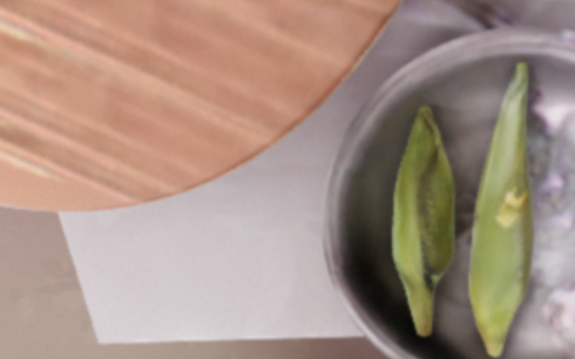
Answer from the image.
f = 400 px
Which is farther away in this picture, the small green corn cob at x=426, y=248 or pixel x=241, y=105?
the small green corn cob at x=426, y=248

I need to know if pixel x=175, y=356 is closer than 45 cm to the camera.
no

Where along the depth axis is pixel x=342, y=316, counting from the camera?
~36.4 cm

